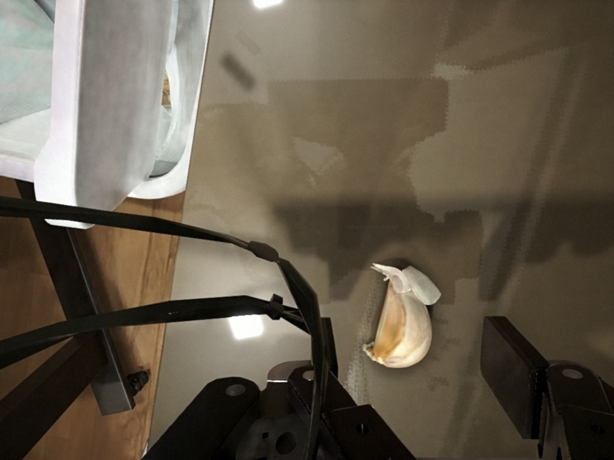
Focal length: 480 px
Looking at this photo, what's the depth of point (174,223)? Answer in cm.
=> 8.7cm
Looking at this photo, what's the depth of point (346,260)? Answer in cm.
=> 18.9cm
Looking at this photo, what's the depth of point (296,287)? Answer in cm.
=> 9.5cm
Looking at this photo, what's the depth of point (184,184)? Answer in cm.
=> 53.4cm
